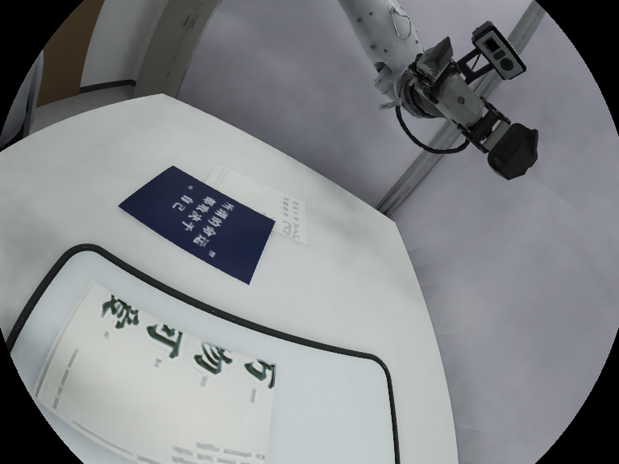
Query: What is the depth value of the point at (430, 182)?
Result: 45.3cm
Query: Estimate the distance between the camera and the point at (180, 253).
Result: 16.2cm
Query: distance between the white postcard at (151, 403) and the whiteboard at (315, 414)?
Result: 10.7cm
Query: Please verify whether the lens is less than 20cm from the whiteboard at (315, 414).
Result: Yes
